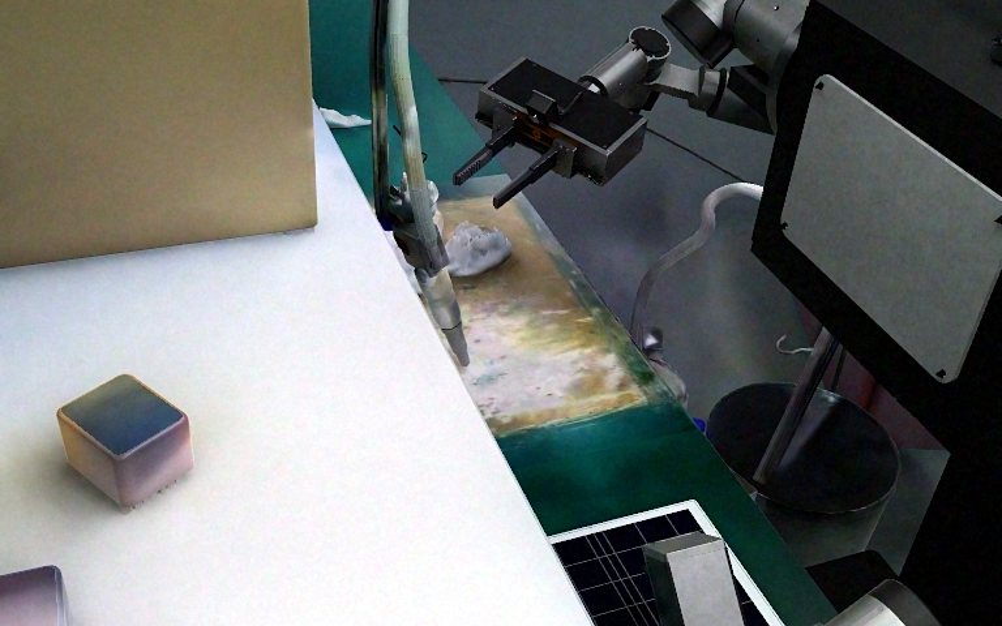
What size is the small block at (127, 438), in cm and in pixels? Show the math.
Actual span ≈ 5.2 cm
Edge pixels: (95, 388), (160, 490)
Span in pixels = sqrt((160 - 95)^2 + (490 - 388)^2) = 121 px
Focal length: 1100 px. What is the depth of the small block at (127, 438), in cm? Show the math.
Depth = focal length * actual span / span in pixels = 1100 * 5.2 / 121 = 47.3 cm
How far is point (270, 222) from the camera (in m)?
0.62
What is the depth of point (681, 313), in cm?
256.2
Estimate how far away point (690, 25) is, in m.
1.05
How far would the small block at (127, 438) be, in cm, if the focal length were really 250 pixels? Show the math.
Depth = focal length * actual span / span in pixels = 250 * 5.2 / 121 = 10.7 cm
